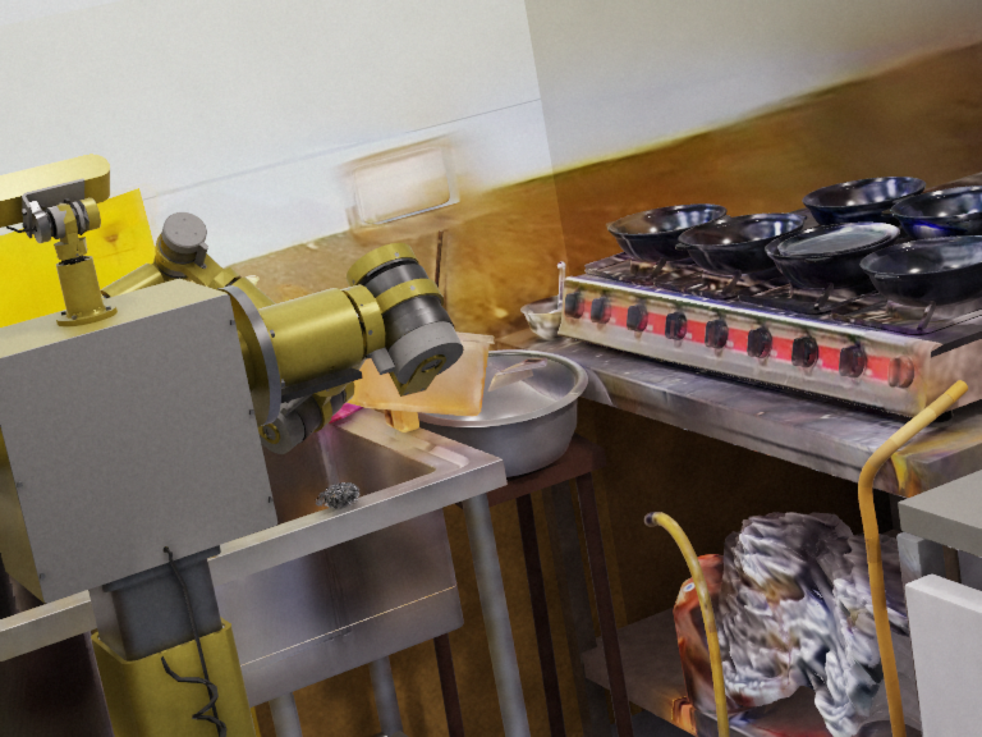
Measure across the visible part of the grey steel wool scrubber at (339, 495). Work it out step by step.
Physical size ≈ 5.9 cm
Endpoints: (319, 495), (359, 495)
Size in the image = 359 - 319 = 40 px
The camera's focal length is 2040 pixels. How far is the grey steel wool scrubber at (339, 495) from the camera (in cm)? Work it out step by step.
Distance from the camera = focal length × physical size / size in the image = 2040 × 5.9 / 40 = 300.9 cm
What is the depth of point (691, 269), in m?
3.276
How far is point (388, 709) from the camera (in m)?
3.525
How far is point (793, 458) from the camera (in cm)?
287.8
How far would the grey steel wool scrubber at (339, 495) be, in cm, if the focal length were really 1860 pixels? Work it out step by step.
Distance from the camera = focal length × physical size / size in the image = 1860 × 5.9 / 40 = 274.4 cm
